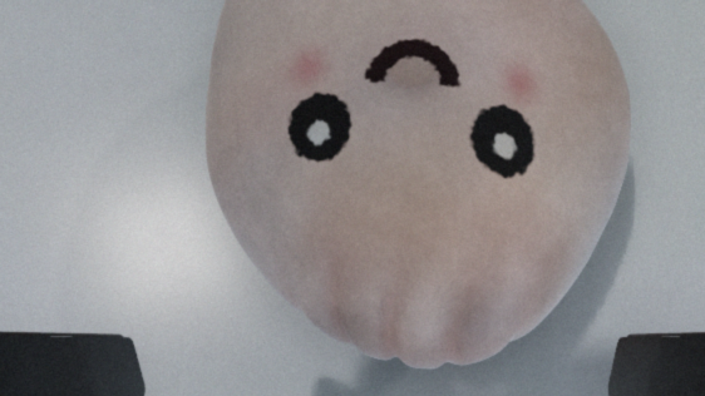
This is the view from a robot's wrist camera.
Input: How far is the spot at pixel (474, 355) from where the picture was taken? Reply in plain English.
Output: Maybe 128 mm.
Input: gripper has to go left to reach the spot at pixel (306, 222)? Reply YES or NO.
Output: YES
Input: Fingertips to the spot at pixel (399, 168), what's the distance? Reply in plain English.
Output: 31 mm away.
